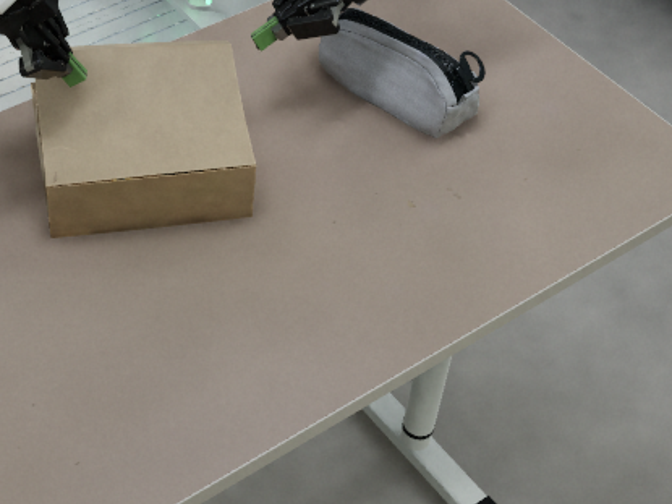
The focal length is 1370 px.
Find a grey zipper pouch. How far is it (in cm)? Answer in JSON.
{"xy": [416, 80], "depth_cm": 172.7}
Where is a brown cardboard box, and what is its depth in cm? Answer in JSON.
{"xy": [177, 85], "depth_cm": 163.4}
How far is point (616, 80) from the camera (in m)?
3.19
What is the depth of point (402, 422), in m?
2.44
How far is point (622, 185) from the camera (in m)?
1.69
